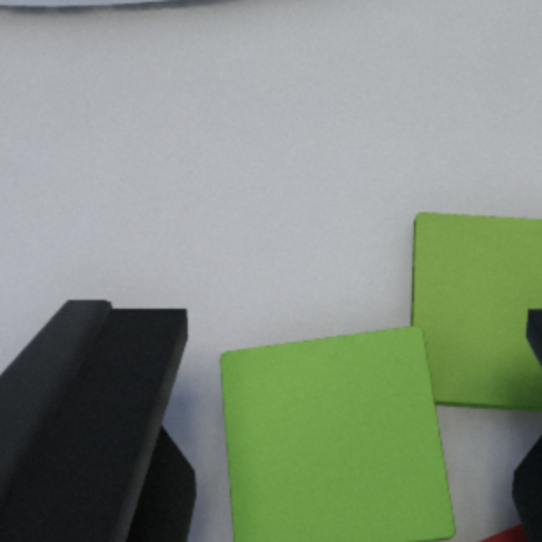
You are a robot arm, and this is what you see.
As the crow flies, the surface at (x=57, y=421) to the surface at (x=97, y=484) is 1 centimetre.
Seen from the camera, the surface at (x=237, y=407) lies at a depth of 12 centimetres.
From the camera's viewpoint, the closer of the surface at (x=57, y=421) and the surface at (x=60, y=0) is the surface at (x=57, y=421).
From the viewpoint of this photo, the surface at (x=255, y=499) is 11 centimetres away.
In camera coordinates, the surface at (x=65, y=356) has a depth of 8 centimetres.
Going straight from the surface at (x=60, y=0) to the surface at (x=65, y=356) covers 8 centimetres.
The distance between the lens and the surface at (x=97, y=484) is 6 centimetres.
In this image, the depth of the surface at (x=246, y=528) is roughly 11 centimetres.
